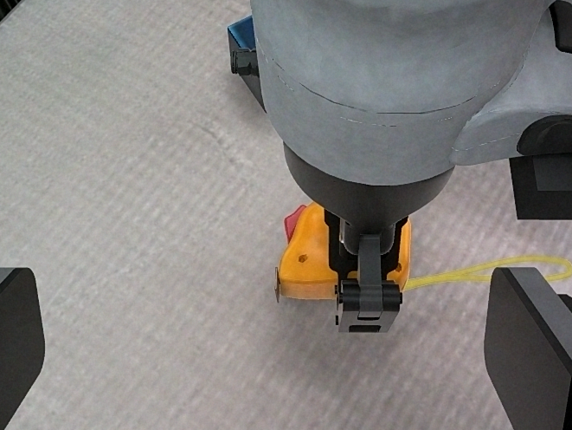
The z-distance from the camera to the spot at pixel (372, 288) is 28 cm.
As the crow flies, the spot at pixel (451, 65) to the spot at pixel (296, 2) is 4 cm.
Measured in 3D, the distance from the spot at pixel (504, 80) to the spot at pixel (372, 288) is 12 cm.
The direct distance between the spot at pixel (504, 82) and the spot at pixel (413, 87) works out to 3 cm.
